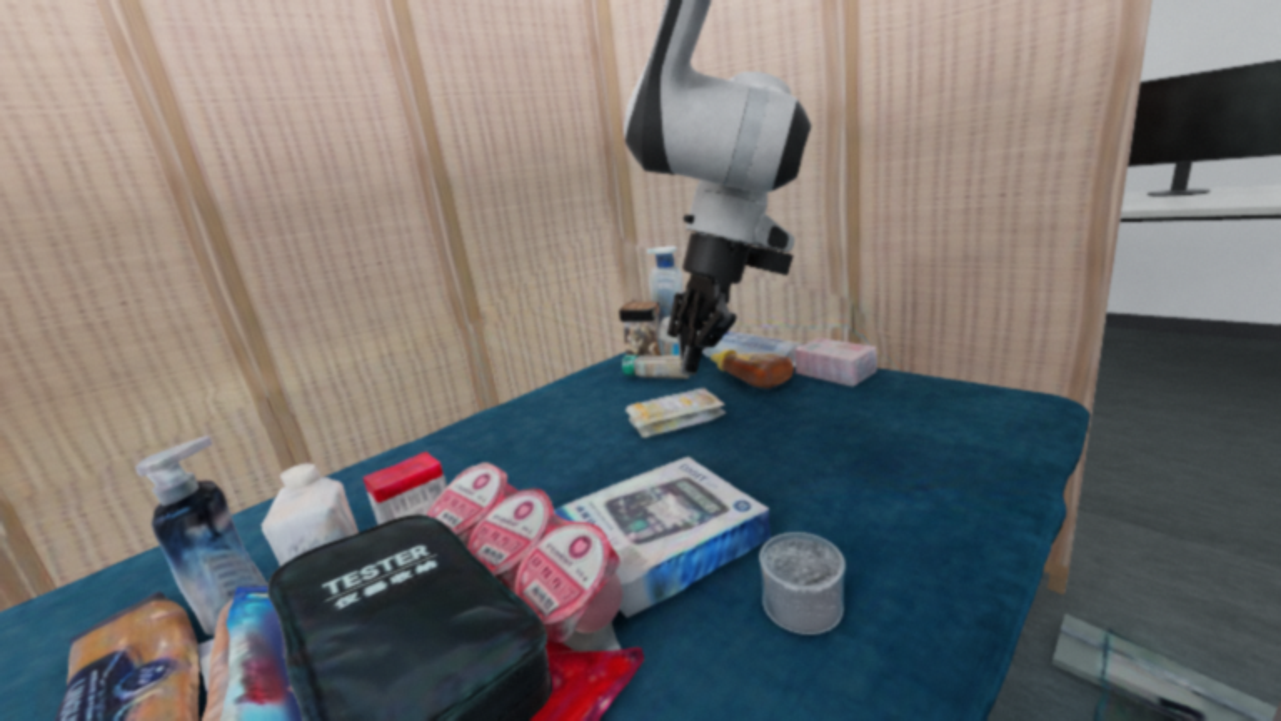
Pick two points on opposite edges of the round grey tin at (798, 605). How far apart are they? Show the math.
Real span ≈ 5.6 cm
Endpoints: (762, 602), (843, 609)
Apparent span = sqrt((843 - 762)^2 + (609 - 602)^2) = 81 px
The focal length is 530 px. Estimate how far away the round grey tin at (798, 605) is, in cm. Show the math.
Distance = focal length * real span / apparent span = 530 * 5.6 / 81 = 36.6 cm
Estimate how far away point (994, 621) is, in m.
0.36
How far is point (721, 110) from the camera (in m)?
0.49
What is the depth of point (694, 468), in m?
0.53
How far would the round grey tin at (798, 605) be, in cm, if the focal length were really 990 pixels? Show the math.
Distance = focal length * real span / apparent span = 990 * 5.6 / 81 = 68.4 cm
